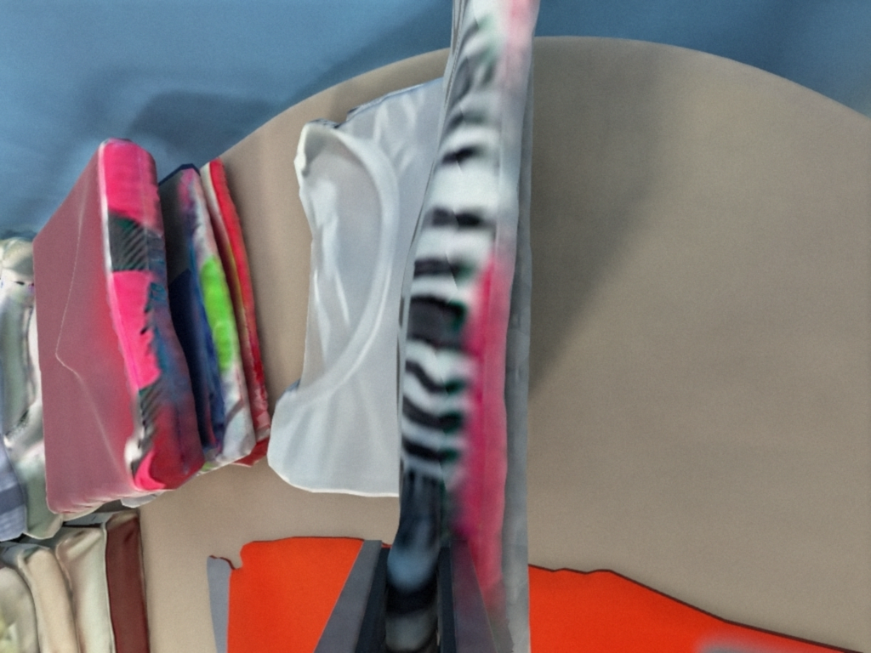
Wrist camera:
### Please report the distance between the fingertips and the folded red shirt at 99,342. Answer in a sentence.
The separation between the fingertips and the folded red shirt at 99,342 measures 29.9 cm.

